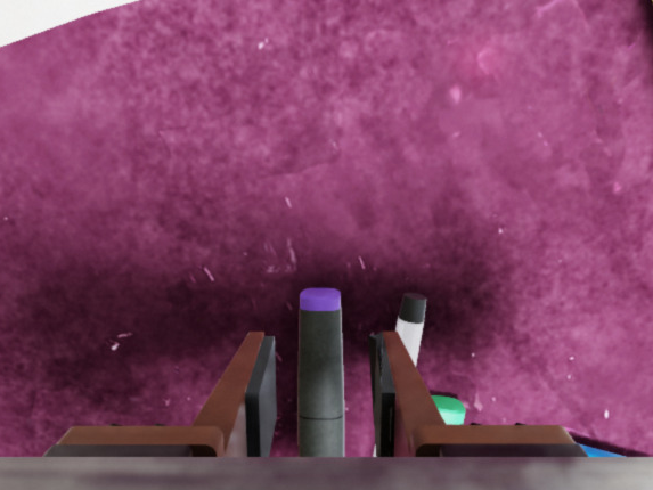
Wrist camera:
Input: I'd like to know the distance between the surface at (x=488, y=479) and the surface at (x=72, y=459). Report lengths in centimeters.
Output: 6.1 cm
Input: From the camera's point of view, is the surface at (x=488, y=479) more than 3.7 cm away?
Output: yes
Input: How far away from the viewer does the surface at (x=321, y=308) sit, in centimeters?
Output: 18.2 cm
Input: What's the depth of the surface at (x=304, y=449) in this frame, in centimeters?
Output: 19.2 cm
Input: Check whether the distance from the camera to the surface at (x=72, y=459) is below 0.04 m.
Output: no
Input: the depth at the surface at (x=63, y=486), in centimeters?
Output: 7.9 cm
